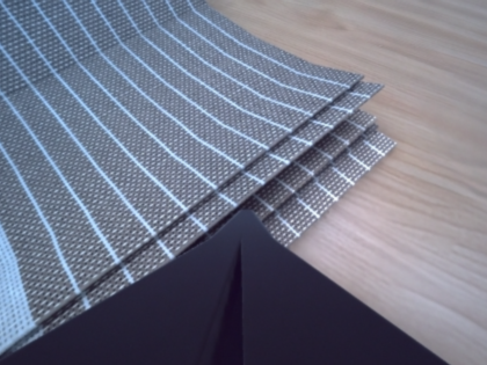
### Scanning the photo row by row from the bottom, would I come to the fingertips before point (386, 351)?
no

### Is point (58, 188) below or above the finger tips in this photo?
above

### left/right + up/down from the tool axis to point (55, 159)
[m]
left by 0.081 / up by 0.011

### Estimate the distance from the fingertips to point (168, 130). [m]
0.059

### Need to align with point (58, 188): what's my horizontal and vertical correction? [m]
left by 0.073 / up by 0.005

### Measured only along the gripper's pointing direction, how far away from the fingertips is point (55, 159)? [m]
0.031

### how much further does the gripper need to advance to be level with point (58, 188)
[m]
0.017

